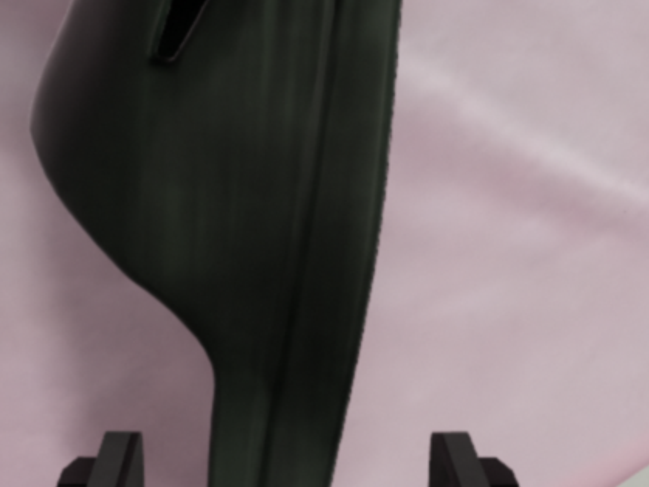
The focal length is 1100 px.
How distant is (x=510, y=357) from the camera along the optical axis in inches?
13.43

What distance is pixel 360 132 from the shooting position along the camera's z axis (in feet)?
0.636

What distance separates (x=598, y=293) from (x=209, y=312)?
170mm

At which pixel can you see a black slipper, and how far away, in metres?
[202, 65], 0.190 metres

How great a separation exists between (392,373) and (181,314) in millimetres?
131

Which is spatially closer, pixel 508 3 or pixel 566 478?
pixel 508 3

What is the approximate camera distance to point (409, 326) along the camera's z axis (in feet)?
1.073

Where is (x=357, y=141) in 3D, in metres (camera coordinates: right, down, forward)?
(0.006, -0.018, 0.195)

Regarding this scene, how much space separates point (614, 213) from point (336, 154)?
6.51 inches

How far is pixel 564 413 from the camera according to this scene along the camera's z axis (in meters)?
0.354

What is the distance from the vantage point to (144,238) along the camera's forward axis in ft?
0.666

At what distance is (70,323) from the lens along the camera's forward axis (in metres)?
0.295

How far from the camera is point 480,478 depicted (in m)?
0.197

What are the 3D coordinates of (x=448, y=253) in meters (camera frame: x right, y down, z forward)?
(0.036, 0.003, 0.324)

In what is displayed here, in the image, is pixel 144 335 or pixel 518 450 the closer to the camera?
pixel 144 335

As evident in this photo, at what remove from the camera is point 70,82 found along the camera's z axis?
8.22 inches

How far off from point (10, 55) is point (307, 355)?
0.114 meters
